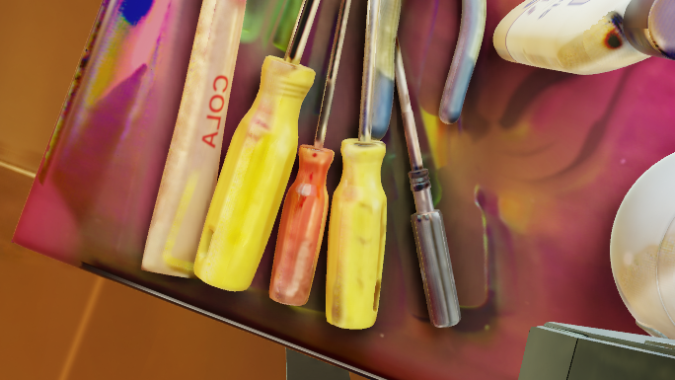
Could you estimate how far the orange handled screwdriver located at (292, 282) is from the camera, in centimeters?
53.3cm
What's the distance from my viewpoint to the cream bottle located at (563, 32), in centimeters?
41.0cm
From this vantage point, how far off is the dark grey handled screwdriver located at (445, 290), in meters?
0.543m
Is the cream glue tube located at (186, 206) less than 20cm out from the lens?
No
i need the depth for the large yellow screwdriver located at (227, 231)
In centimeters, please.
52.0cm
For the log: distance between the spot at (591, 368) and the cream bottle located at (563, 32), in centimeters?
32.1cm
